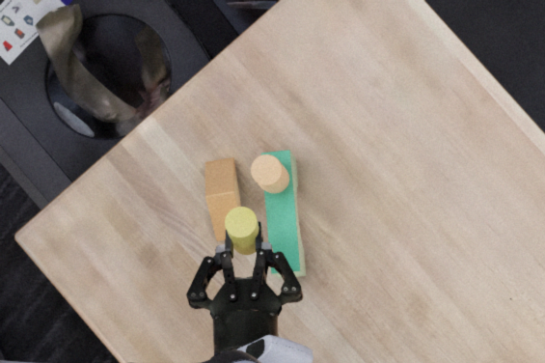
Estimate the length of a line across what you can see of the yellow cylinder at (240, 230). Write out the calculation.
Real size ≈ 3.7 cm
Opposite edges: (226, 230), (258, 230)
Size in pixels = 258 - 226 = 32 px
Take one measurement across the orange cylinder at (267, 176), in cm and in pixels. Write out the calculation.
Real size ≈ 3.7 cm
Opposite edges: (259, 185), (281, 163)
Size in pixels = sqrt((281 - 259)^2 + (185 - 163)^2) = 31 px
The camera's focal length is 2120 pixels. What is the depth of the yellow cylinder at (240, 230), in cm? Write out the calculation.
Depth = focal length * real size / size in pixels = 2120 * 3.7 / 32 = 245.1 cm
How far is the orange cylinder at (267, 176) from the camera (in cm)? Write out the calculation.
Depth = focal length * real size / size in pixels = 2120 * 3.7 / 31 = 253.0 cm
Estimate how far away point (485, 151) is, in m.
2.681
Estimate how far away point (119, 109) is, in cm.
329.7
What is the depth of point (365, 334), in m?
2.673
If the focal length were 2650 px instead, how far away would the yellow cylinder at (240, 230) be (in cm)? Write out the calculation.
Depth = focal length * real size / size in pixels = 2650 * 3.7 / 32 = 306.4 cm
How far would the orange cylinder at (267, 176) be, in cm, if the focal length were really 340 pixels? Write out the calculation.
Depth = focal length * real size / size in pixels = 340 * 3.7 / 31 = 40.6 cm
